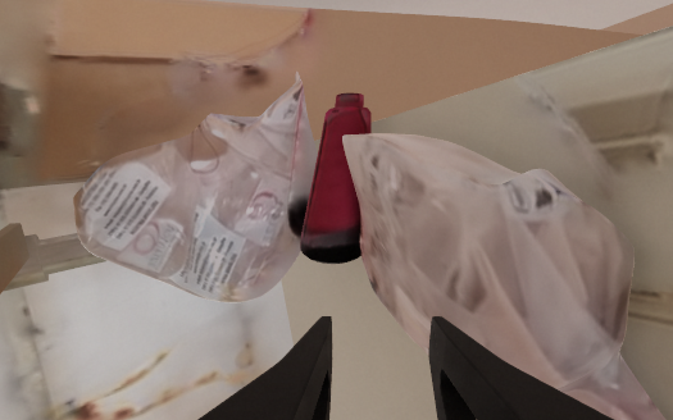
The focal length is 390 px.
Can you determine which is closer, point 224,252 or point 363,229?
point 363,229

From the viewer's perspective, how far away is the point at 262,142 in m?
0.27

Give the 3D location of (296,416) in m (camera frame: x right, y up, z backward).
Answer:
(-0.006, -0.031, -0.057)

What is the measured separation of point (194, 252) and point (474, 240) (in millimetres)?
192

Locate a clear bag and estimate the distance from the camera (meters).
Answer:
(185, 233), 0.260 meters

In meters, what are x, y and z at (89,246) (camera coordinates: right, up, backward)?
(-0.161, -0.024, -0.261)

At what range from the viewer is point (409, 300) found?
0.565 feet

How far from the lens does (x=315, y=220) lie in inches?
9.23

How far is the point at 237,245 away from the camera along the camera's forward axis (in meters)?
0.26

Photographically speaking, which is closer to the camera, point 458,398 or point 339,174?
point 458,398

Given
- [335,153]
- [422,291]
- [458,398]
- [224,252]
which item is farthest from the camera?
[224,252]

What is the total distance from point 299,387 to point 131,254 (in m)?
0.24

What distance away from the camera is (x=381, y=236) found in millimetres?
188

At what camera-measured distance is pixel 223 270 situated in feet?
0.87

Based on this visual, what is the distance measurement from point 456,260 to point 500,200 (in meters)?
0.03

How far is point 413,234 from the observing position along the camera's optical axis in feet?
0.53

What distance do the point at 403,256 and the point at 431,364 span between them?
6.6 centimetres

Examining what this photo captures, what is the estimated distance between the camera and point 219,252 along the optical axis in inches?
10.26
